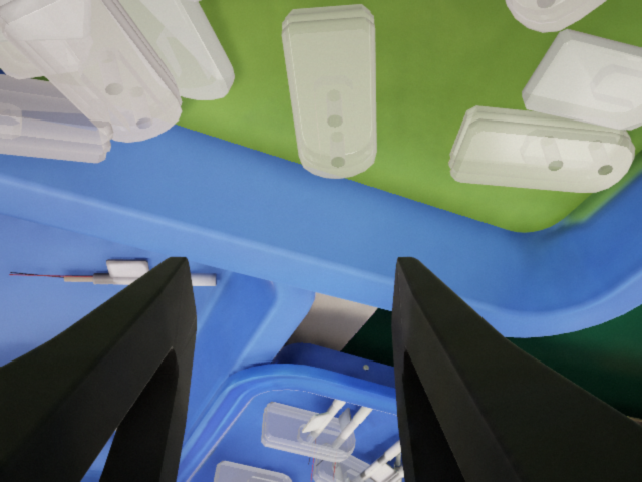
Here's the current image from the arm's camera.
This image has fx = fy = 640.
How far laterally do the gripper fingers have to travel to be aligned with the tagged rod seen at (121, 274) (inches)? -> left 2.9
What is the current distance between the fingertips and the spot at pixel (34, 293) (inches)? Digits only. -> 7.8
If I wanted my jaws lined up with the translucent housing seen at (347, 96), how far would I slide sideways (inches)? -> right 0.4
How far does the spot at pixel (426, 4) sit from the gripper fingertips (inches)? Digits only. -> 3.3
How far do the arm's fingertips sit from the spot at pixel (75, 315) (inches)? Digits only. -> 8.1
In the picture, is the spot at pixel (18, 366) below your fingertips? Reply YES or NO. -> YES
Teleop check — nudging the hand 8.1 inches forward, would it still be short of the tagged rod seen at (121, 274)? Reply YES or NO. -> NO
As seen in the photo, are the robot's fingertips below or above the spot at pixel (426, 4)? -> below
